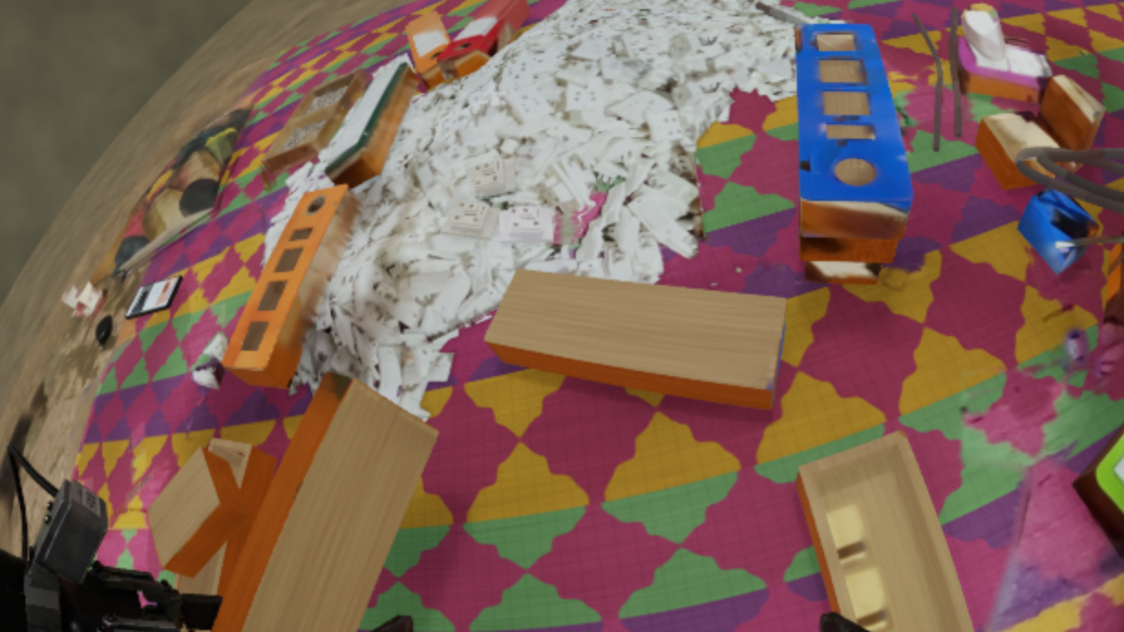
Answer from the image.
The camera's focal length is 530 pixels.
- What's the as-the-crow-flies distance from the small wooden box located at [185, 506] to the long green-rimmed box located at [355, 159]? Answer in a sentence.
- My estimate is 0.440 m.
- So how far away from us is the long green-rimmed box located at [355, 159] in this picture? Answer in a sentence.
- The camera is 0.601 m from the long green-rimmed box located at [355, 159].
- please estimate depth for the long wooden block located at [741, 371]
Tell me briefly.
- Around 0.361 m.
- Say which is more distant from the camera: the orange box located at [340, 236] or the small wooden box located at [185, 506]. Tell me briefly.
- Probably the orange box.
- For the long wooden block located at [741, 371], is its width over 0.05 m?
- Yes.
